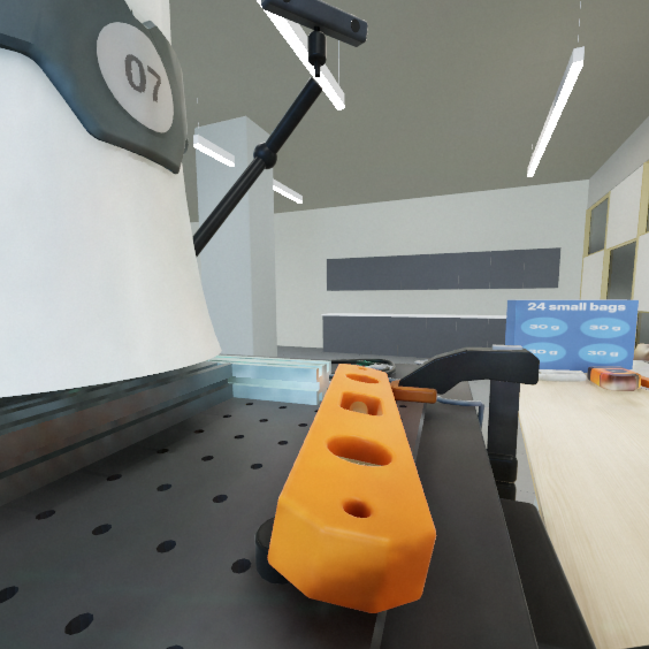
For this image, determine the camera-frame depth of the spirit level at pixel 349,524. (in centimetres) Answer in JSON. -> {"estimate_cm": 7.1}
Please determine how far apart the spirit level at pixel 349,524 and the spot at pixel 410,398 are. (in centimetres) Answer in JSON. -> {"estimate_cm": 17.3}
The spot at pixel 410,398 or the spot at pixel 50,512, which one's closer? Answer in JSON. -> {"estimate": "spot at pixel 50,512"}
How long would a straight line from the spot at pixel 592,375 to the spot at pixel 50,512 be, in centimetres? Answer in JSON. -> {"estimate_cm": 101.3}
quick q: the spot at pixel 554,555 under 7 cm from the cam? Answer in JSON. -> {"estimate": false}
